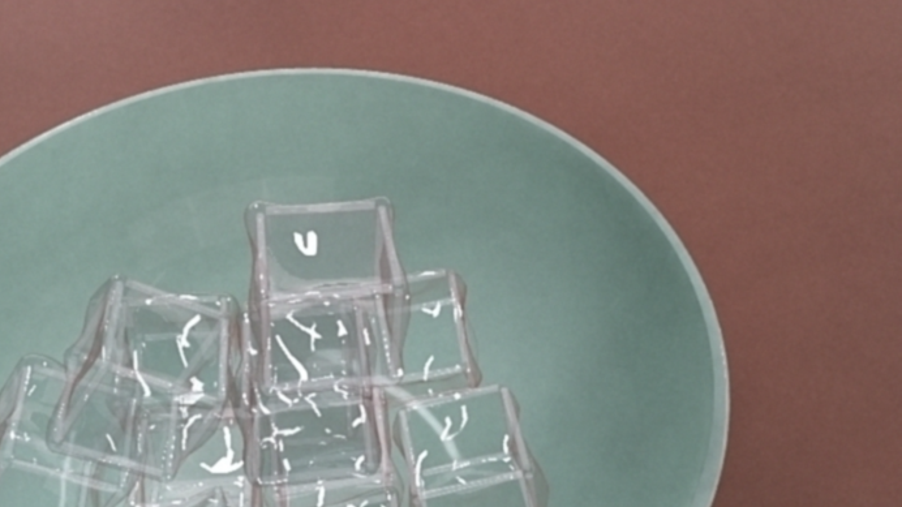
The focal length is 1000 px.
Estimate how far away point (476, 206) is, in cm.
21.0
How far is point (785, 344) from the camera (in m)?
0.23
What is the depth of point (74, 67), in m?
0.32
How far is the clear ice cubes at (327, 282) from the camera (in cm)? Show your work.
Real span: about 2.8 cm
Endpoints: (324, 203), (333, 390)
Span in pixels = sqrt((333 - 324)^2 + (390 - 203)^2) = 187 px
Distance from the camera = focal length * real span / span in pixels = 1000 * 2.8 / 187 = 15.0 cm
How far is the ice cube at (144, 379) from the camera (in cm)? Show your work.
Real span: about 2.8 cm
Endpoints: (119, 470), (169, 293)
Span in pixels = sqrt((169 - 119)^2 + (470 - 293)^2) = 184 px
Distance from the camera = focal length * real span / span in pixels = 1000 * 2.8 / 184 = 15.2 cm
